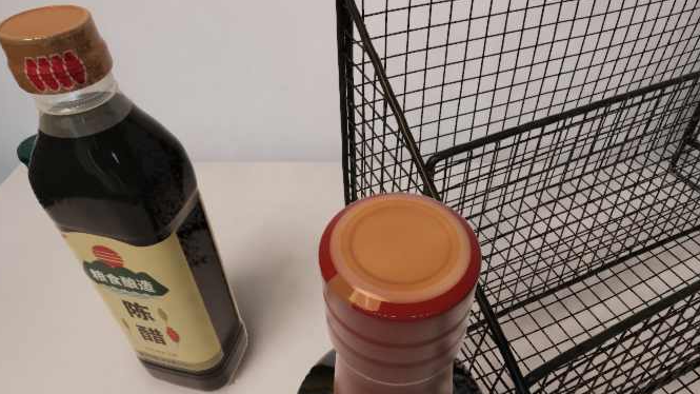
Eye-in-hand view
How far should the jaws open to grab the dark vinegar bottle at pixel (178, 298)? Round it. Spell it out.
Seven centimetres.

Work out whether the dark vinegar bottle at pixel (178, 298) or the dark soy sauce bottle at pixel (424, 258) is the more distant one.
The dark vinegar bottle.

